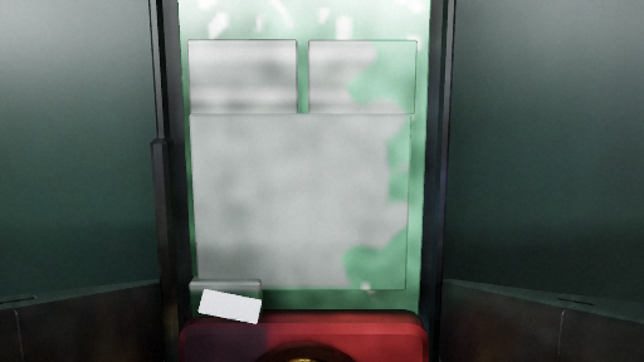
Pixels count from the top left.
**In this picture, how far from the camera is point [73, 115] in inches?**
5.7 inches.

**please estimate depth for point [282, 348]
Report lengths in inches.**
4.0 inches.

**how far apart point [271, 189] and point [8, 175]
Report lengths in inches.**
3.5 inches.

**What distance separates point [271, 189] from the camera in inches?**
4.0 inches.

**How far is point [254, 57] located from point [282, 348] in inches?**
2.1 inches.

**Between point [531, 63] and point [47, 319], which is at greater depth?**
Point [531, 63].

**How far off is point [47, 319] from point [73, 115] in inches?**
3.4 inches.

